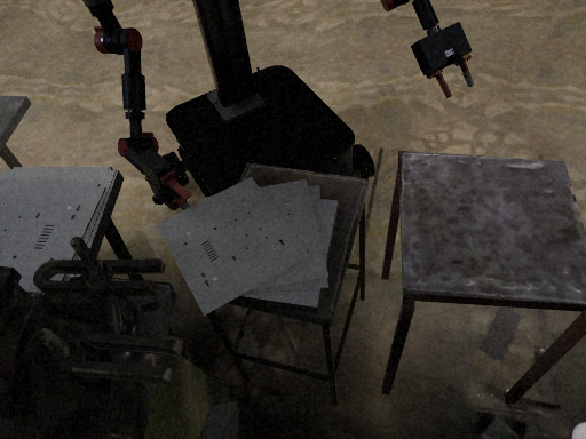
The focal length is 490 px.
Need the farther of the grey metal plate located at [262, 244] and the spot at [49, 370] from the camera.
The farther one is the grey metal plate located at [262, 244].
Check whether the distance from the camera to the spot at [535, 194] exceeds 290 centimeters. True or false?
False
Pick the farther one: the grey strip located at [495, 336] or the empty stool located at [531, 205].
I'd go with the grey strip.
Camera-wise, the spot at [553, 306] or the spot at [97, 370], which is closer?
The spot at [97, 370] is closer.
